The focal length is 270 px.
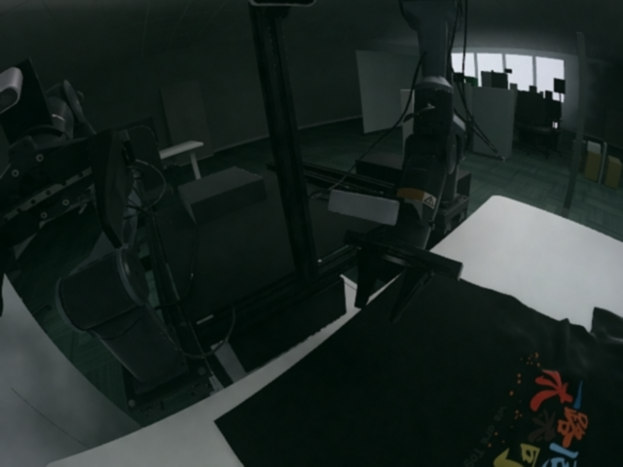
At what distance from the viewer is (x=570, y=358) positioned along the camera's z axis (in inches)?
8.77

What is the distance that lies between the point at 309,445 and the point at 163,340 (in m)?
0.200

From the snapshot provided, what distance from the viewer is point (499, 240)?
1.625 feet

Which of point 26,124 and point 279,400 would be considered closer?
point 26,124

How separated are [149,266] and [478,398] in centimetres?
73.0

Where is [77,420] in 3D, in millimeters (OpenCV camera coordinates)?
(-587, 470, 385)

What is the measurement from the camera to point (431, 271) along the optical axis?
11.52 inches

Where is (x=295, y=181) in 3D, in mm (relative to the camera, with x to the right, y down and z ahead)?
(-23, -75, 388)

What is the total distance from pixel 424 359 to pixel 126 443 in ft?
1.344

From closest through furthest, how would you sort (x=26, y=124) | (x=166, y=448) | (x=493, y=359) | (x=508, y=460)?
(x=26, y=124), (x=508, y=460), (x=166, y=448), (x=493, y=359)

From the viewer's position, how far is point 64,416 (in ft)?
1.121

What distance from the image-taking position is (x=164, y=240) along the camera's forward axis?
67.3 centimetres

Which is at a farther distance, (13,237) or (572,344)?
(572,344)

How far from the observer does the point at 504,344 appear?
0.287m

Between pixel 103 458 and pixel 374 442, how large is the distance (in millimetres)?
345

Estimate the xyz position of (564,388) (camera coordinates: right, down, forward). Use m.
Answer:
(0.317, 0.195, 0.196)

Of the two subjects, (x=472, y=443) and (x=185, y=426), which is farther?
(x=185, y=426)

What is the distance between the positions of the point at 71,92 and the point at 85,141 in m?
0.160

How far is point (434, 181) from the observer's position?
0.311 meters

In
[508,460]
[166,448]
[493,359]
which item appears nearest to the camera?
[508,460]

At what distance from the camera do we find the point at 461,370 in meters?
0.277

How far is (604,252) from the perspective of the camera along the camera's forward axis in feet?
1.221

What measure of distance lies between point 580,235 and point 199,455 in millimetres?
864
